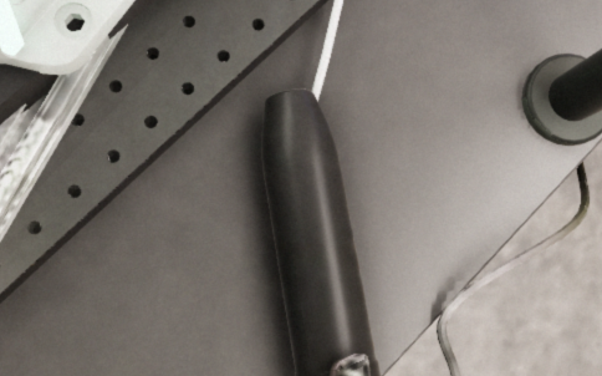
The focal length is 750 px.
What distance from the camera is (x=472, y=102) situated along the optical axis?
416 millimetres

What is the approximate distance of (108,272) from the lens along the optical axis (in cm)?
37.7

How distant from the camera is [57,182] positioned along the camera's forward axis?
0.37m

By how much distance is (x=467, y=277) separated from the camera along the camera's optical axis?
39.9 centimetres

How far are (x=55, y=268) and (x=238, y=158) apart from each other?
107 mm

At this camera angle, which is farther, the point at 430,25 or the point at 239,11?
the point at 430,25

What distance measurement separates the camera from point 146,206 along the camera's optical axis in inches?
15.15

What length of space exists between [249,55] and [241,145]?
0.05m

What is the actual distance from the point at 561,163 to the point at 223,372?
215 millimetres

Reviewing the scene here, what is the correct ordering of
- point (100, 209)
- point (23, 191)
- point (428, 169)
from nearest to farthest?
point (23, 191) → point (100, 209) → point (428, 169)

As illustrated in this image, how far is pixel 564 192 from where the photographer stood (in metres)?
1.45

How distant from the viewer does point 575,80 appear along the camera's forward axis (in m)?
0.38

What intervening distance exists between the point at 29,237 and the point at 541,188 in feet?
0.88

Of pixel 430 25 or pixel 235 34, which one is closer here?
pixel 235 34

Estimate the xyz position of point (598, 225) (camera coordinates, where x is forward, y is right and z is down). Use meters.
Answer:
(1.444, 0.571, 0.073)

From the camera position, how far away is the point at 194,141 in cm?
39.3

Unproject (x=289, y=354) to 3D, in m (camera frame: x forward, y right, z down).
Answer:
(0.382, -0.006, 0.084)
